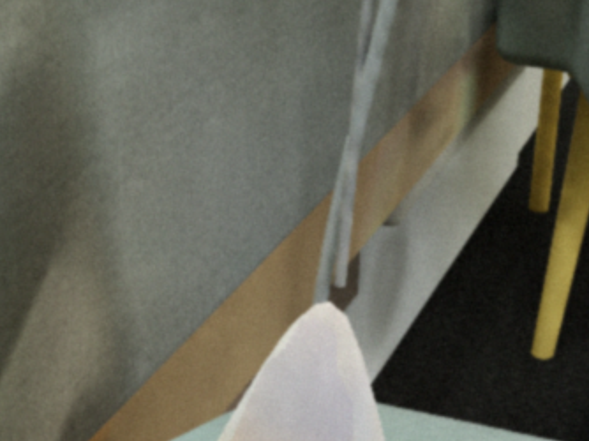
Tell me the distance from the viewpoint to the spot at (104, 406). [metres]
0.689 m
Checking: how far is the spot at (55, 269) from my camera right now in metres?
0.625 m
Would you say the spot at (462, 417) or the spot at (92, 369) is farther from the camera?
the spot at (462, 417)
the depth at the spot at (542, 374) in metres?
1.459 m
